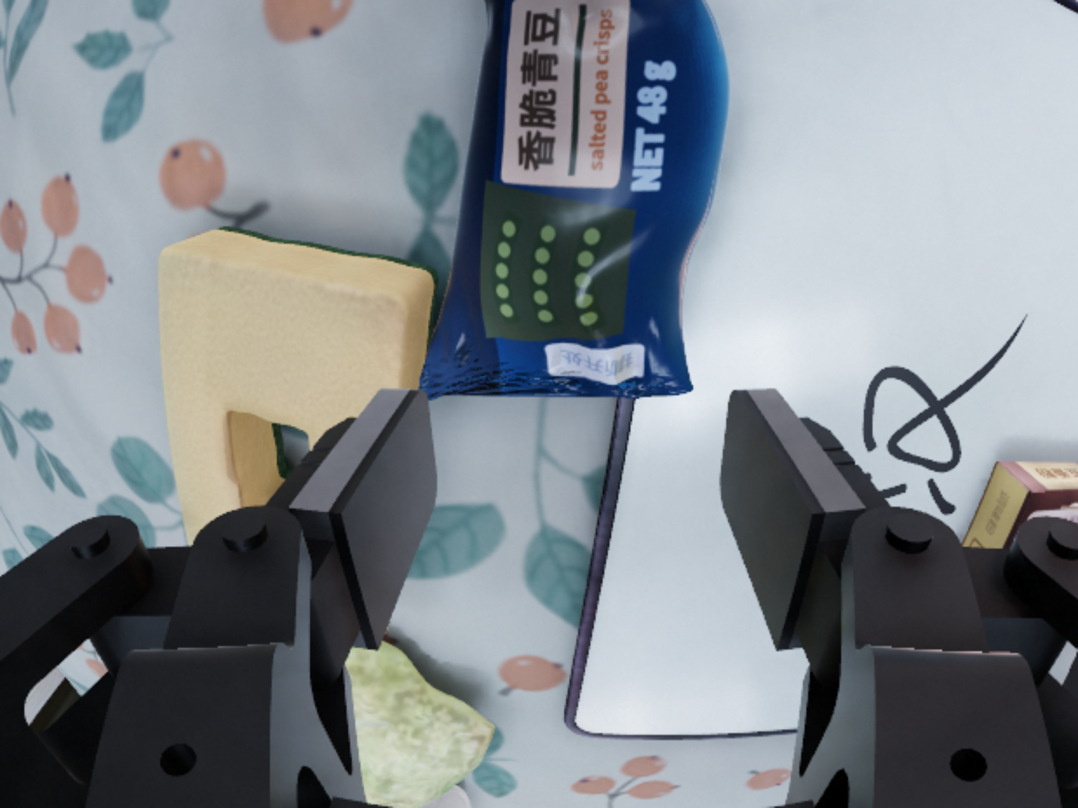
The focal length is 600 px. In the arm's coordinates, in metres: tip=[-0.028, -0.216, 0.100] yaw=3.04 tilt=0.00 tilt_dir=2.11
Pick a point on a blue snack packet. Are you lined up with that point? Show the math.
Blue snack packet: pixel (605, 148)
Where the gripper would land: (578, 359)
Offset right in the image ≈ 0.005 m
Offset up in the image ≈ 0.046 m
Image right, in the arm's axes = (cos(yaw), sin(yaw)) = (cos(3.04), sin(3.04)) = (-0.995, 0.101)
Image up, in the arm's axes = (-sin(yaw), cos(yaw)) = (-0.101, -0.995)
Move = offset right × image right + offset up × image up = 0.005 × (-0.995, 0.101) + 0.046 × (-0.101, -0.995) = (-0.010, -0.045) m
Goal = tip + move = (-0.028, -0.216) + (-0.010, -0.045) = (-0.038, -0.261) m
Distance to move = √((-0.010)² + (-0.045)²) = 0.046 m
Lined up (within 0.02 m)? 0.046 ≥ 0.02, so no
